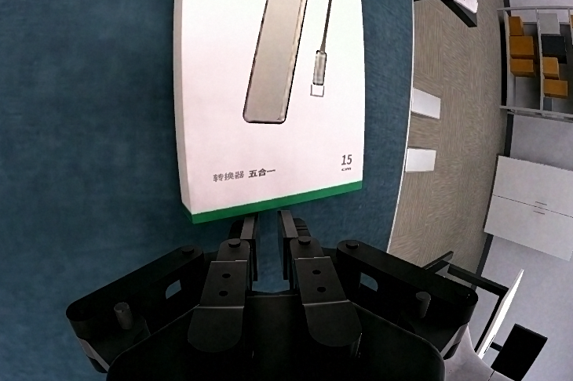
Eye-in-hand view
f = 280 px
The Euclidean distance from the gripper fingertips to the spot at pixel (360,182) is 7.1 centimeters.
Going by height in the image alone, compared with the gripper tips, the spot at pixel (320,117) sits higher.
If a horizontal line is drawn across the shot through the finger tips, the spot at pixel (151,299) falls below it.
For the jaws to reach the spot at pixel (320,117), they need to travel 2.9 centimeters right, 6.0 centimeters up and 1.6 centimeters forward.
